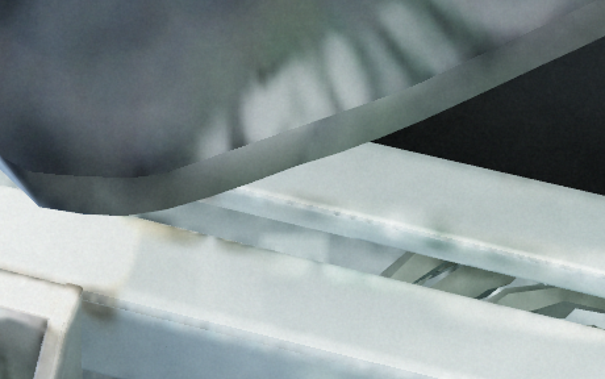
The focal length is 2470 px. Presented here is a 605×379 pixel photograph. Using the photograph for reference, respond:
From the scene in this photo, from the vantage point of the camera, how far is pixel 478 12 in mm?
265

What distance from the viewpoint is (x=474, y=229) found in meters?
0.33

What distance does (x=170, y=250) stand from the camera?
325 mm

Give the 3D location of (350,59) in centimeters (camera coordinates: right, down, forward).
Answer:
(0.5, -1.4, 26.2)

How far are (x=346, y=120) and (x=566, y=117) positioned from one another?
0.406 ft

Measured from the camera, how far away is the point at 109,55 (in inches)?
10.32

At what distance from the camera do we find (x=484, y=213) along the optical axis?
33.1 cm

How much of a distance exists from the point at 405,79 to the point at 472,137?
12.1 centimetres

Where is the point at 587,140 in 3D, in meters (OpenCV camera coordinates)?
(0.044, -0.008, 0.381)

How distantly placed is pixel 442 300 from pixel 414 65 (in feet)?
0.21

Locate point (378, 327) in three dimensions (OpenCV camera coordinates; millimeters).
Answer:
(10, 18, 316)

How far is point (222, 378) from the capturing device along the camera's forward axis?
0.32 meters

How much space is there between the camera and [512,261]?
32.7 cm

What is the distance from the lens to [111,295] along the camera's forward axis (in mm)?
319

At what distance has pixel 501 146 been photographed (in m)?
0.38
